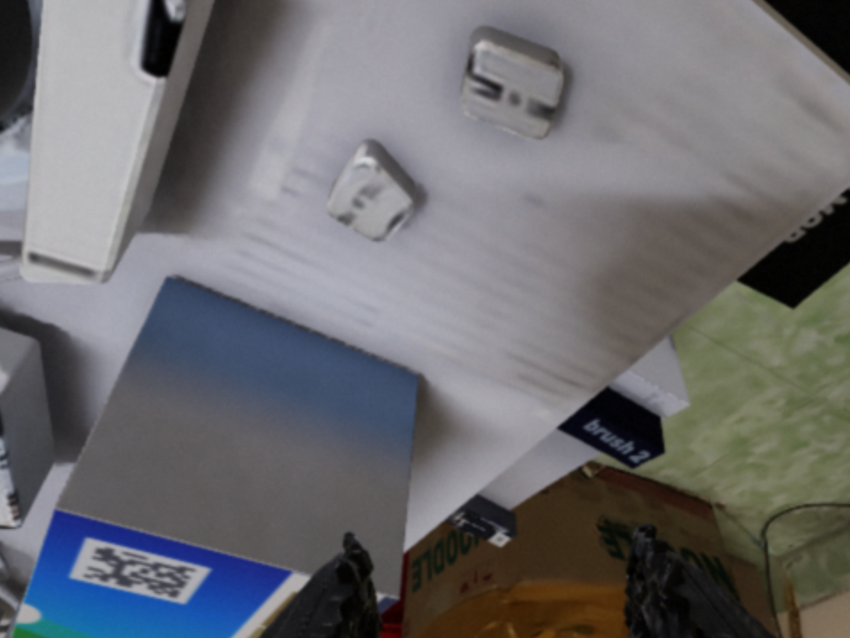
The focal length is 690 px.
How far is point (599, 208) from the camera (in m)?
0.173
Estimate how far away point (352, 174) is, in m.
0.156
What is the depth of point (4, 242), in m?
0.183
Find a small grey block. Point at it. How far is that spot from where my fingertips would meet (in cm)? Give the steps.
Where the fingertips would meet: pixel (504, 578), depth: about 9.1 cm
Small grey block: pixel (524, 95), depth: about 14.2 cm
Ahead = object depth - fingertip depth = 14.2 - 9.1 = 5.1 cm
Right of the fingertips: about 0.7 cm
Down from the fingertips: about -8.2 cm
Straight-line distance = sqrt(ahead^2 + right^2 + down^2) = sqrt(5.1^2 + 0.7^2 + (-8.2)^2) = 9.7 cm
